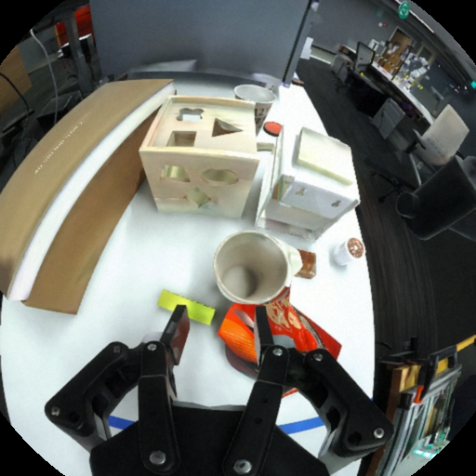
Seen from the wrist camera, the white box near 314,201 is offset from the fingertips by eleven centimetres to the right.
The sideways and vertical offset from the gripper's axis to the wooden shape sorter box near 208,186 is three centimetres to the left and eight centimetres up.
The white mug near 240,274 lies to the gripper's right.
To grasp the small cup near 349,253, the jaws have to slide right.
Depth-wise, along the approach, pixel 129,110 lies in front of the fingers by sixteen centimetres.
